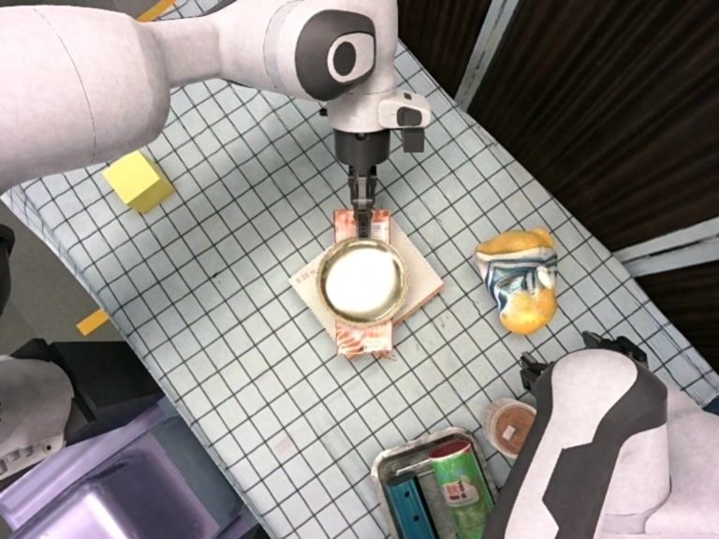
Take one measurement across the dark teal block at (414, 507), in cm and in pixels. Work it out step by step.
True size ≈ 5.2 cm
Endpoints: (396, 515), (427, 503)
Apparent size = √((427 - 396)² + (515 - 503)²) = 33 px
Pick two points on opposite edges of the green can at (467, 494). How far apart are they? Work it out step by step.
True size ≈ 6.5 cm
Endpoints: (446, 503), (486, 488)
Apparent size = √((486 - 446)² + (503 - 488)²) = 43 px
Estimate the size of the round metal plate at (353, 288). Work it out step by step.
True size ≈ 13.9 cm
Endpoints: (315, 281), (409, 281)
Apparent size = 409 - 315 = 94 px
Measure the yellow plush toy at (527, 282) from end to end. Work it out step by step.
True size ≈ 15.4 cm
Endpoints: (505, 232), (546, 323)
Apparent size = √((546 - 505)² + (323 - 232)²) = 100 px
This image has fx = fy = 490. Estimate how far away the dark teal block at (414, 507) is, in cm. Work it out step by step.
Depth = focal length · true size / apparent size = 490 · 5.2 / 33 = 77.2 cm
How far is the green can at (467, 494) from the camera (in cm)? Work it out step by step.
Depth = focal length · true size / apparent size = 490 · 6.5 / 43 = 74.1 cm
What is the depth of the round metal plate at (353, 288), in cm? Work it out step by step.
Depth = focal length · true size / apparent size = 490 · 13.9 / 94 = 72.5 cm
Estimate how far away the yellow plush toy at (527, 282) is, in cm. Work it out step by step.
Depth = focal length · true size / apparent size = 490 · 15.4 / 100 = 75.5 cm
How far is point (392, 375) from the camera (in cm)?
82.1
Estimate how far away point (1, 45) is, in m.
0.29
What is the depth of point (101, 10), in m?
0.35
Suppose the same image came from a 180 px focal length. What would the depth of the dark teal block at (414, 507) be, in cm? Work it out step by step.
Depth = focal length · true size / apparent size = 180 · 5.2 / 33 = 28.4 cm
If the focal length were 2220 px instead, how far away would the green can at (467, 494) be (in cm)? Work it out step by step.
Depth = focal length · true size / apparent size = 2220 · 6.5 / 43 = 335.6 cm
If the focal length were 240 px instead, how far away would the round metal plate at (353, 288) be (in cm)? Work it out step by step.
Depth = focal length · true size / apparent size = 240 · 13.9 / 94 = 35.5 cm
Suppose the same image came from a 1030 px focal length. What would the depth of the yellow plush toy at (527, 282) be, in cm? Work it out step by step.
Depth = focal length · true size / apparent size = 1030 · 15.4 / 100 = 158.6 cm
